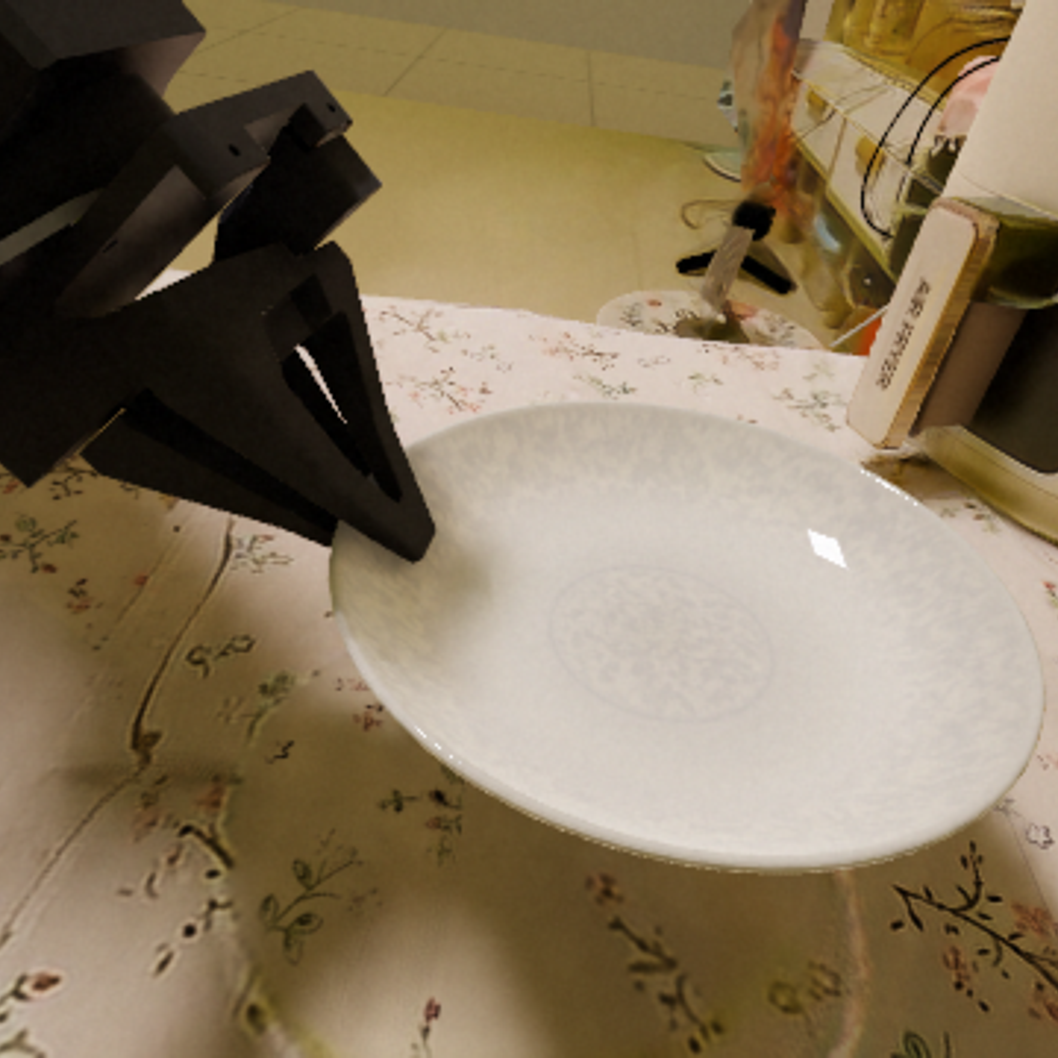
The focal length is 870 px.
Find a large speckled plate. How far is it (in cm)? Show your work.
Location: (756, 706)
Endpoints: (335, 536), (1040, 738)
Apparent span = sqrt((1040 - 335)**2 + (738 - 536)**2) = 733 px
True span ~ 16.3 cm
Distance = focal length * true span / apparent span = 870 * 16.3 / 733 = 19.3 cm
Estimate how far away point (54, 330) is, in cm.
17.6
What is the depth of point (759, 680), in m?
0.22
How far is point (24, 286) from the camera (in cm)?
17.1
